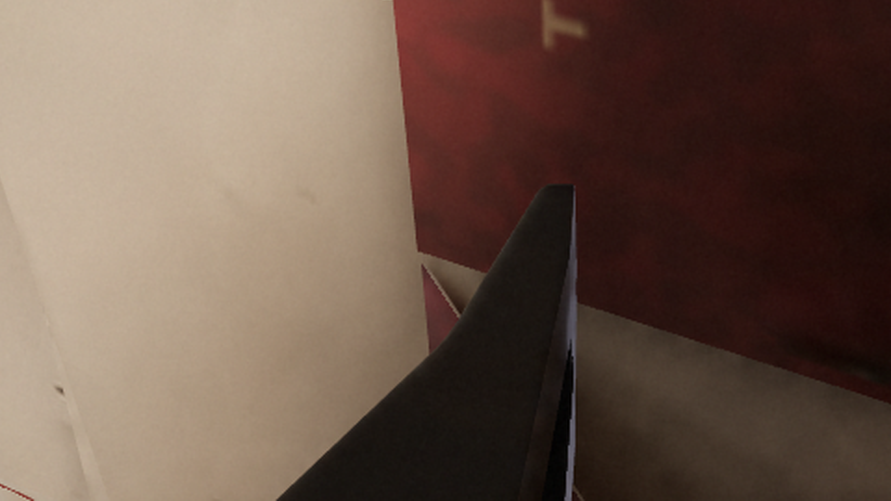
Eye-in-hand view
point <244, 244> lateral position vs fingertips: Left 69mm.
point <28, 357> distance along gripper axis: 65mm.
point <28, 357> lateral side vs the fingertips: Left.
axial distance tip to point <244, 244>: 38mm.
